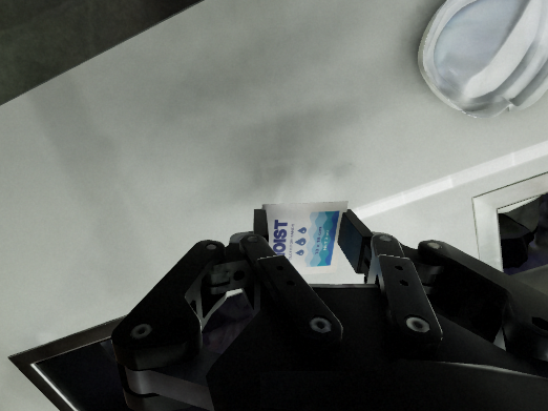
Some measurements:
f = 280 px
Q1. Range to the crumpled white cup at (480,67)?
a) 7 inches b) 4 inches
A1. a) 7 inches

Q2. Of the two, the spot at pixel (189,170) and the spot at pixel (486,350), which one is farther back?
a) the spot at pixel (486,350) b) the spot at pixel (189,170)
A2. b) the spot at pixel (189,170)

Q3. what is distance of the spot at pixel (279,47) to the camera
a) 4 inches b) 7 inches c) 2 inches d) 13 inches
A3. b) 7 inches

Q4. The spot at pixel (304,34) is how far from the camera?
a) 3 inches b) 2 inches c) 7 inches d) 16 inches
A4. c) 7 inches

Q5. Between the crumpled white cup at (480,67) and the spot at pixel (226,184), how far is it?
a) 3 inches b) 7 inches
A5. b) 7 inches

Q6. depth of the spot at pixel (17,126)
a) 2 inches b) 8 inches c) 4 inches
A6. b) 8 inches

